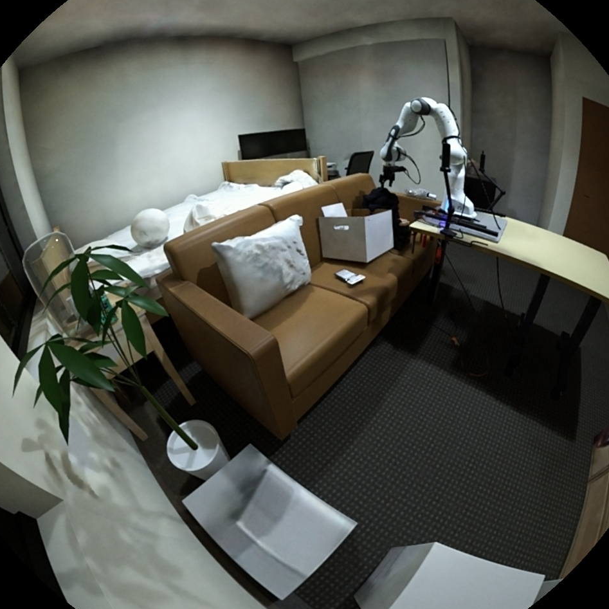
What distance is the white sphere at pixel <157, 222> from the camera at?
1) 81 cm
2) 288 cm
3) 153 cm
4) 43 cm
3) 153 cm
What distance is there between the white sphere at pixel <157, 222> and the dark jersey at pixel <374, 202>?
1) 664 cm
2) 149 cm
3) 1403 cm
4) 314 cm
2) 149 cm
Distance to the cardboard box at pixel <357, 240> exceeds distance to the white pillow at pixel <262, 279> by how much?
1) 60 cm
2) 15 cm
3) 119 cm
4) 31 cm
4) 31 cm
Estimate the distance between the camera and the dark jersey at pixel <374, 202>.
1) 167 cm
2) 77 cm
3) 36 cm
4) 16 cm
1) 167 cm
